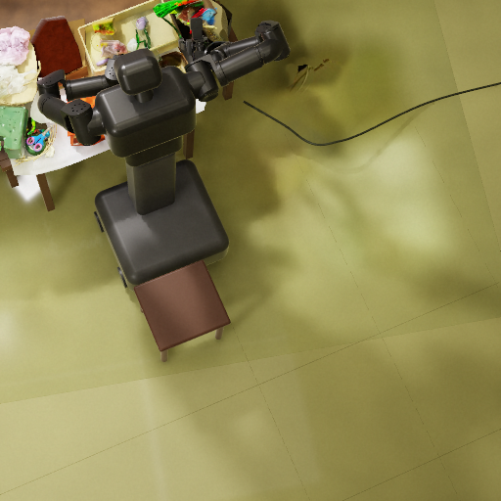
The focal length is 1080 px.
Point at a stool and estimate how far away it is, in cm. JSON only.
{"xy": [175, 298], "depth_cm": 449.3}
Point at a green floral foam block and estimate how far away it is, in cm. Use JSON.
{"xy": [16, 138], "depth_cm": 428.1}
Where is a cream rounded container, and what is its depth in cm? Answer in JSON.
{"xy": [27, 98], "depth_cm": 433.0}
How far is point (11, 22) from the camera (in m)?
4.551
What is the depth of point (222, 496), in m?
4.591
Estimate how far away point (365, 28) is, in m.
5.311
